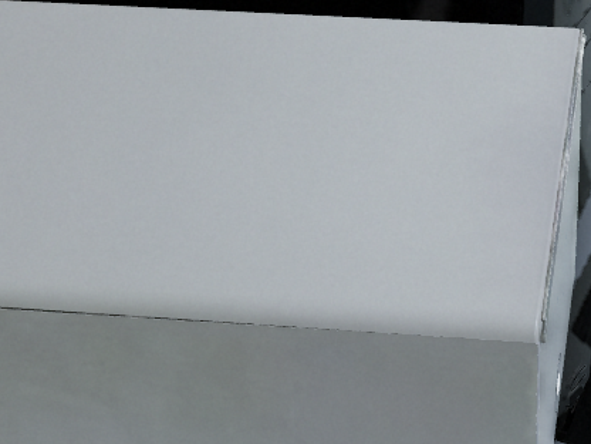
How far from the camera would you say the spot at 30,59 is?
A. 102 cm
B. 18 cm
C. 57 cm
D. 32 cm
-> A.
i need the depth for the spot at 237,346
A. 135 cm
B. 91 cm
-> B.
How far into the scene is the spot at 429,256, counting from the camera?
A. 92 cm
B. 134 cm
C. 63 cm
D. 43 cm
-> A.
